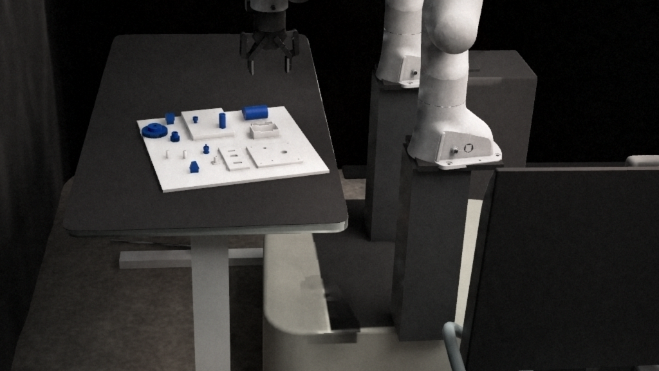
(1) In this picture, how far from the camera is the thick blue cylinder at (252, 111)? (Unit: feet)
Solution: 8.2
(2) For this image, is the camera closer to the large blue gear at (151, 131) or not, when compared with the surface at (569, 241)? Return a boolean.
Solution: false
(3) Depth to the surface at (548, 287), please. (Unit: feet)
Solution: 4.6
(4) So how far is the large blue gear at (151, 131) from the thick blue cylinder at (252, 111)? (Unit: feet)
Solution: 0.9
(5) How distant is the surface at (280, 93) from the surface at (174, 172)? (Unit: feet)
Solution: 1.8
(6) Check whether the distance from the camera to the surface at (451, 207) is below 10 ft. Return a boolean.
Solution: true
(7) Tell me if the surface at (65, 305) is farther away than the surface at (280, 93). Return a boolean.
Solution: true
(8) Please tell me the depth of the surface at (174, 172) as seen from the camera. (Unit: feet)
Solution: 7.3
